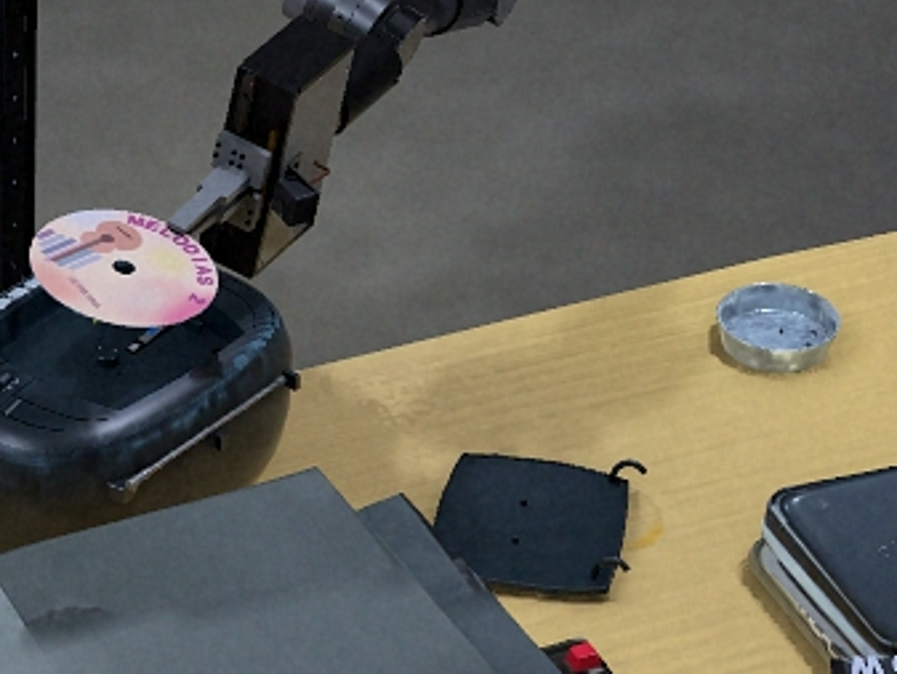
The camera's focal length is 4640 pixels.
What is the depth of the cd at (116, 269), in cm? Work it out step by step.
True size ≈ 11.9 cm
Edge pixels: (32, 269), (214, 269)
Size in the image = 214 - 32 = 182 px
Depth = focal length · true size / size in the image = 4640 · 11.9 / 182 = 303.4 cm
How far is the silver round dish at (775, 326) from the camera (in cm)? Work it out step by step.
True size ≈ 8.3 cm
Edge pixels: (721, 327), (837, 327)
Size in the image = 837 - 721 = 116 px
Depth = focal length · true size / size in the image = 4640 · 8.3 / 116 = 332.0 cm
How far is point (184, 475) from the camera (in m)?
3.049
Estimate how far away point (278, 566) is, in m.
2.738
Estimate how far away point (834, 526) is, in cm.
305.4
